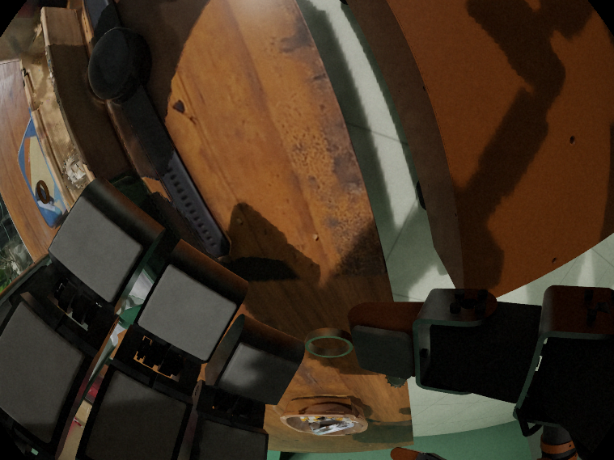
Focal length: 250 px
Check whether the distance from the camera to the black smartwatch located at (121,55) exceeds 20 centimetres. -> No.
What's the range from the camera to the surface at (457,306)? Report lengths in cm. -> 6.6 centimetres.
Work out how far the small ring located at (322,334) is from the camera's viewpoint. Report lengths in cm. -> 9.5 centimetres.
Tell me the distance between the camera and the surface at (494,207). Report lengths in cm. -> 21.7 centimetres.
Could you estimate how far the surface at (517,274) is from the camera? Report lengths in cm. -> 25.4 centimetres.
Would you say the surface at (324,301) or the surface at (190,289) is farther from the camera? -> The surface at (324,301).
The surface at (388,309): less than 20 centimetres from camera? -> Yes.
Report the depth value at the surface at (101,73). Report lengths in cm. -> 9.2 centimetres.
